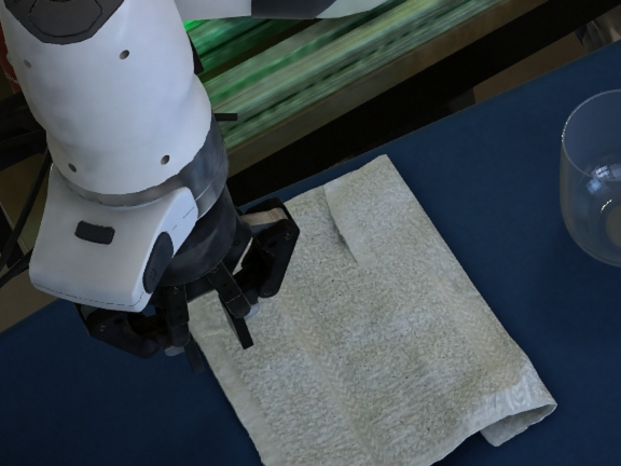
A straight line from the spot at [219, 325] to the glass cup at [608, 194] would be 0.27 metres long.
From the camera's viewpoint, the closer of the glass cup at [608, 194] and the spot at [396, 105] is the glass cup at [608, 194].
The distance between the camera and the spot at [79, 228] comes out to 1.12 metres.
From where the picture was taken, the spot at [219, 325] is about 1.40 metres away.
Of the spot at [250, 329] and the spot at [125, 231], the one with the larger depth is the spot at [250, 329].
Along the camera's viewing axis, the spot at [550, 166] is 1.43 metres out.
